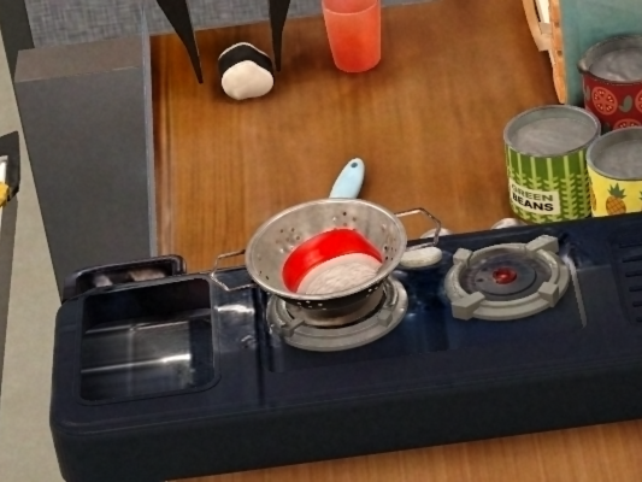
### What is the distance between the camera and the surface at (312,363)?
5.4 feet.

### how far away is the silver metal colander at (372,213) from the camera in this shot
5.5 feet.

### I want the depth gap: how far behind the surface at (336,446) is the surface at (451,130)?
1.0 feet.

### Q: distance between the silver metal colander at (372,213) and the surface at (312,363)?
0.3 feet.

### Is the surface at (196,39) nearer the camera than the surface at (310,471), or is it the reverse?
The surface at (310,471).

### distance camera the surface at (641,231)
5.6 feet.

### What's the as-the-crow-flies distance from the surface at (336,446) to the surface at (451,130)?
1.2 feet.

